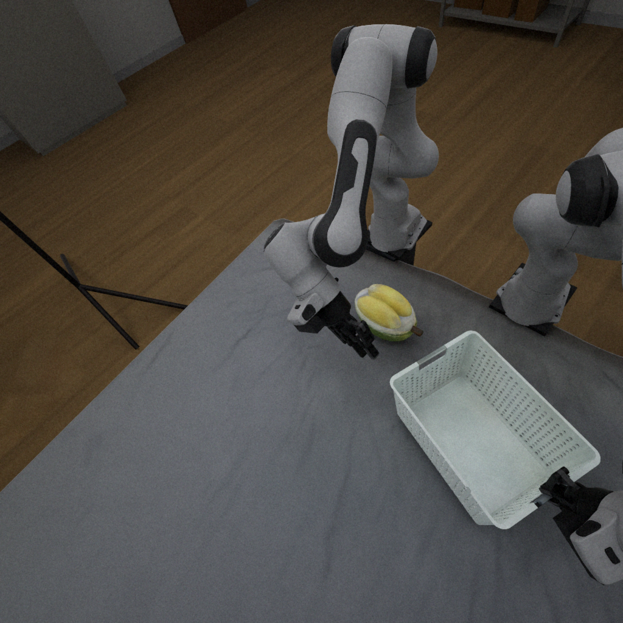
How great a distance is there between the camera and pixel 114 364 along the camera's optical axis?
191.9 centimetres

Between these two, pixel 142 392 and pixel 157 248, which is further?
pixel 157 248

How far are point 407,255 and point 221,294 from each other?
0.71 metres

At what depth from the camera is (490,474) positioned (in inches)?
35.69

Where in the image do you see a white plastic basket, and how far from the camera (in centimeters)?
(507, 468), 90.8 centimeters

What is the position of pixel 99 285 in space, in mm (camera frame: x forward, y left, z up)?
(2243, 1267, 158)

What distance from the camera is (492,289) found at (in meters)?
1.82

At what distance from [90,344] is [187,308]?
96.7cm

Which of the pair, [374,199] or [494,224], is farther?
[494,224]

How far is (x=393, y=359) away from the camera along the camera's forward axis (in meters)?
1.11

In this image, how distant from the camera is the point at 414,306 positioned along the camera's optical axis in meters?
1.20

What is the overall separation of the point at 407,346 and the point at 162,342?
2.736 feet

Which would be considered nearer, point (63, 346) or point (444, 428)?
point (444, 428)

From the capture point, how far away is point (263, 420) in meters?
1.07

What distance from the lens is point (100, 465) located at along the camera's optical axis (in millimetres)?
1097

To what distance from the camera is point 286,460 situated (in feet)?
3.29

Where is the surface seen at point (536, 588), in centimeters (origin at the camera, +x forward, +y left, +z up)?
(78.9, -47.4, -58.2)

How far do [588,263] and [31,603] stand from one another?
241.8 cm
